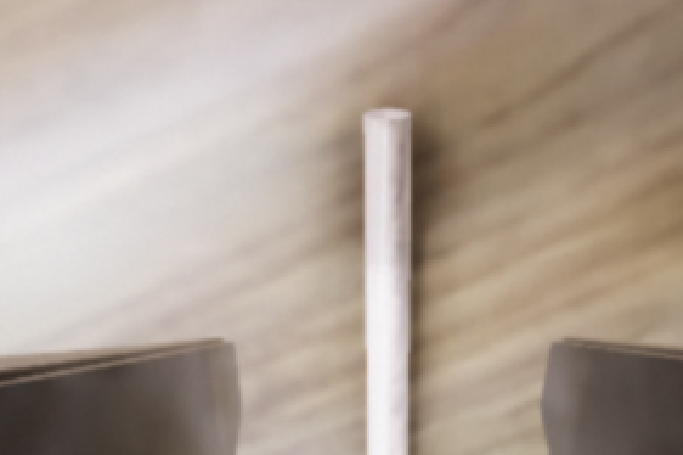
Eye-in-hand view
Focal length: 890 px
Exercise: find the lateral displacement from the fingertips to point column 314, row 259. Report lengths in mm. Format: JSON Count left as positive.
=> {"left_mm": 10}
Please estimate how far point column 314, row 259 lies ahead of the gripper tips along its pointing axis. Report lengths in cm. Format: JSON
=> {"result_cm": 2.7}
